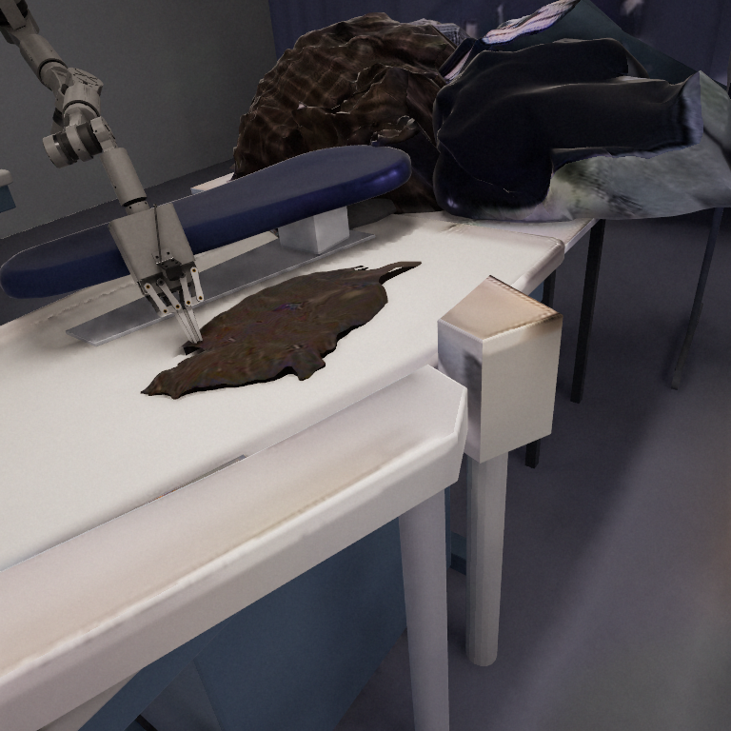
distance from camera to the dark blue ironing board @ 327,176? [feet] 3.9 feet
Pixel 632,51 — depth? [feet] 5.5 feet
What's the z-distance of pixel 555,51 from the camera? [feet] 4.9 feet
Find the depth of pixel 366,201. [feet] 4.8 feet
